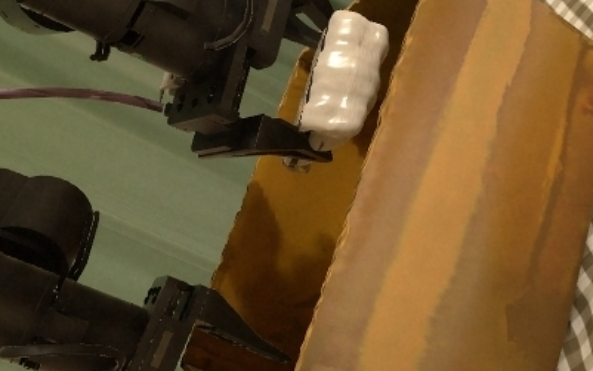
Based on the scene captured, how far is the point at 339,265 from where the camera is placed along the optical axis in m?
0.390

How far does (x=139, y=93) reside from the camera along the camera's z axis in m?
1.711

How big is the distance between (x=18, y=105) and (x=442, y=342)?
1245 millimetres

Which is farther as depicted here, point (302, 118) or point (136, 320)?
point (136, 320)

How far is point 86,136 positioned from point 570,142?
119.2cm

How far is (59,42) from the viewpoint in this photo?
5.570ft

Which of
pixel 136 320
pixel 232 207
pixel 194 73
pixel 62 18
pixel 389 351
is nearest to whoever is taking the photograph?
pixel 389 351

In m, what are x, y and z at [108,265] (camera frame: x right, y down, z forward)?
(-0.315, 0.135, 1.352)

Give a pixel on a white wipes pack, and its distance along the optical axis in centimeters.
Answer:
(357, 86), 45.3 centimeters

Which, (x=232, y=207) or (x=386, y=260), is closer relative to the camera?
(x=386, y=260)

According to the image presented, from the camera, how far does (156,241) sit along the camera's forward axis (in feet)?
4.614

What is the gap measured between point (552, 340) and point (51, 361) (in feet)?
0.952

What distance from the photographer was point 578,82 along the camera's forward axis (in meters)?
0.472

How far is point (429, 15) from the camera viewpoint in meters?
0.434

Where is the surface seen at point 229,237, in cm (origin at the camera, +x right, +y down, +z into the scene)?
(-5.1, 4.0, 61.5)

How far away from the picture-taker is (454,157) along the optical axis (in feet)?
1.374

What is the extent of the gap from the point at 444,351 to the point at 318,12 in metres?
0.219

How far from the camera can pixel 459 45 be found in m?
0.437
